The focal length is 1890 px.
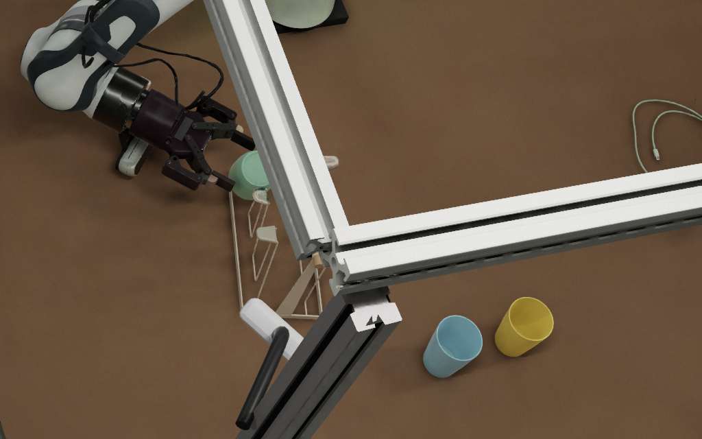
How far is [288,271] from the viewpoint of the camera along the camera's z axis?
284.2 cm

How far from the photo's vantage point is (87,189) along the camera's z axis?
2.800 metres

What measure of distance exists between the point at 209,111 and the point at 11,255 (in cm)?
36.3

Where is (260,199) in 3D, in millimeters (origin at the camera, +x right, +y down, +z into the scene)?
(-129, -28, 2705)

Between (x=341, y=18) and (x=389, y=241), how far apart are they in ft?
5.470

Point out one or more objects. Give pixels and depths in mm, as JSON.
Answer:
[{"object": "yellow cup", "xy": [512, 335], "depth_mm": 2832}, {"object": "light blue cup", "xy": [444, 359], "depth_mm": 2773}, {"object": "white wire cup rack", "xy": [294, 299], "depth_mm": 2751}, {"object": "pale green charger cable", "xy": [657, 158], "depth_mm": 3164}]

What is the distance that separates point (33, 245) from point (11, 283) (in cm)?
7.1

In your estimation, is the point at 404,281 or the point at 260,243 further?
the point at 260,243

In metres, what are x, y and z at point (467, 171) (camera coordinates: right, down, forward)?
(0.187, -0.077, 3.035)

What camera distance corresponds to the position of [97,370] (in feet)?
8.747

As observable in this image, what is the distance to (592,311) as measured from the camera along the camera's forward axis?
2.982 metres

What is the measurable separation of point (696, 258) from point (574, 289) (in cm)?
24.1

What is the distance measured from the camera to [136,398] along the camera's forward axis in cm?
266.5

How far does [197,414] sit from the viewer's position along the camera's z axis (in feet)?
8.801

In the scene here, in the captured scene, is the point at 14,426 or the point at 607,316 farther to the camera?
the point at 607,316

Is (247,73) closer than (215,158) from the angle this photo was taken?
Yes

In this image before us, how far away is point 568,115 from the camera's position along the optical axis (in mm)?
3156

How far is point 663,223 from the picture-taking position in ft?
5.116
